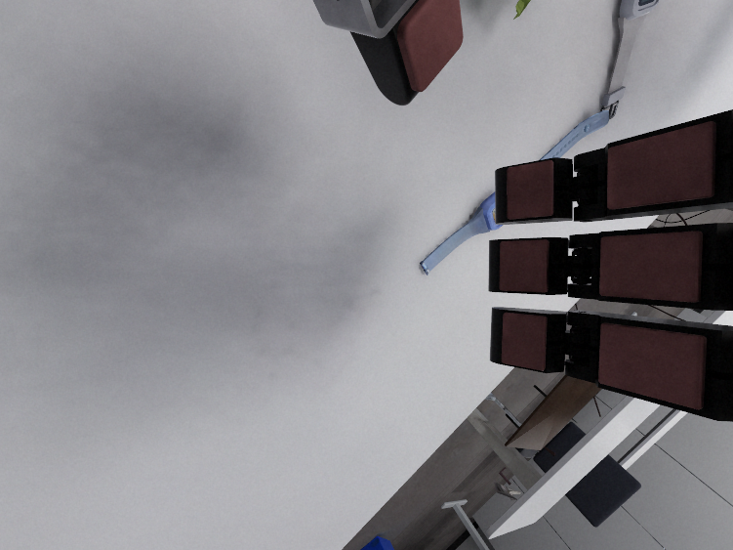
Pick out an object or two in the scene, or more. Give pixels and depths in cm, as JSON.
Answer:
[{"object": "white watch", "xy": [631, 13], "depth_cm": 25.6}, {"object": "blue watch", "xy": [482, 225], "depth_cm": 30.6}]

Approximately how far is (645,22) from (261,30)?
1.062ft

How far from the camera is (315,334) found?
28.9 centimetres

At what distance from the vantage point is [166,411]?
255 mm

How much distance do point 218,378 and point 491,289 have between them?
21.6cm

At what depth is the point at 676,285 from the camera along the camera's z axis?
11.4 centimetres

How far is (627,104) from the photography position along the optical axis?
0.328 meters

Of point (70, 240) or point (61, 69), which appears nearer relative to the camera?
point (61, 69)

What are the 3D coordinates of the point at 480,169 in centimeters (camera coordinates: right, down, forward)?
(9.6, -8.8, 28.1)

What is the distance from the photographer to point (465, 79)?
230mm

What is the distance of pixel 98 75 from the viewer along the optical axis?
14.4 cm

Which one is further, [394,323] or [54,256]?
[394,323]

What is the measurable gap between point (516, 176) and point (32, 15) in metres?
0.204

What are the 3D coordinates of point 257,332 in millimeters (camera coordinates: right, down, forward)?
(-84, 45, 257)

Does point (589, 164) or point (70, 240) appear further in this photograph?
point (70, 240)

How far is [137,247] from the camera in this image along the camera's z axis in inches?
7.33

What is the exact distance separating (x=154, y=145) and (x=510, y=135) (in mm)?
255

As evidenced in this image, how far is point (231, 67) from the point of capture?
165 mm
